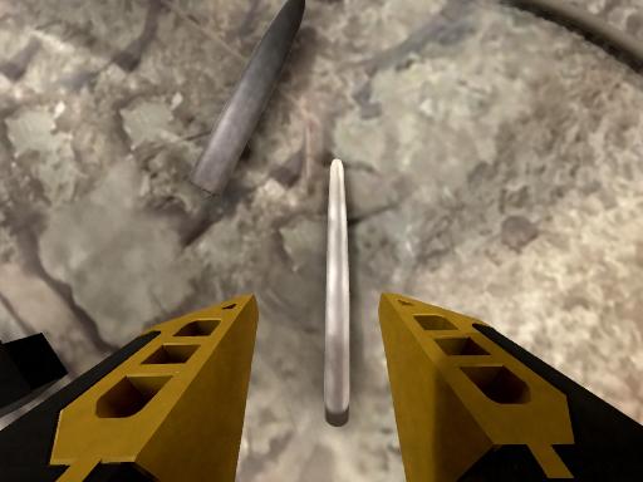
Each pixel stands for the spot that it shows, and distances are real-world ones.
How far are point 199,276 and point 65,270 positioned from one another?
0.10 meters

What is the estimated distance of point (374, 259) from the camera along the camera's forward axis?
0.15 m

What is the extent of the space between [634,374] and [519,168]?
16.1cm

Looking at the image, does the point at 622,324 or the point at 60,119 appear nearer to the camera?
the point at 622,324

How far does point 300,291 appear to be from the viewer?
0.504ft

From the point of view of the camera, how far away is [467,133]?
0.15 meters

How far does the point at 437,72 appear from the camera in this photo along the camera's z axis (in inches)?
6.17

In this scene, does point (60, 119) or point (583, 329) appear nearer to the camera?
point (583, 329)

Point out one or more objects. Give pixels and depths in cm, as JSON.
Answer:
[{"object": "power cable", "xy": [589, 24], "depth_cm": 14.7}, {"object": "tapered grey rod", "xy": [279, 47], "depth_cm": 14.2}]

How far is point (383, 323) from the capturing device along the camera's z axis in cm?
8.9

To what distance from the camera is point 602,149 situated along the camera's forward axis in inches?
5.93

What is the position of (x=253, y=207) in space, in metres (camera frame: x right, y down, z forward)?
(-0.052, -0.025, 0.158)

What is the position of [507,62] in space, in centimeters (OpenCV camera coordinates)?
(14.0, -13.4, 15.5)

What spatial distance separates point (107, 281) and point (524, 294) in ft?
1.01

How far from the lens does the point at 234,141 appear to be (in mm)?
140

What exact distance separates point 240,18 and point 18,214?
0.23 metres

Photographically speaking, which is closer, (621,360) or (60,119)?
(621,360)

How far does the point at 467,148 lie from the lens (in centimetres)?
15.4
